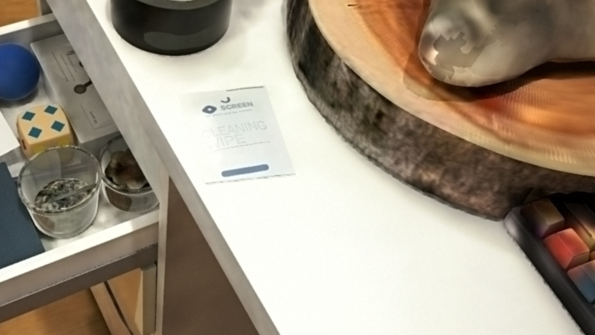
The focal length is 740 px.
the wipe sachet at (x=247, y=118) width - 66 mm
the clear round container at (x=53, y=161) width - 77 mm
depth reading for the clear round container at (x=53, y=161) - 763 mm
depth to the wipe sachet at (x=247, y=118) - 538 mm
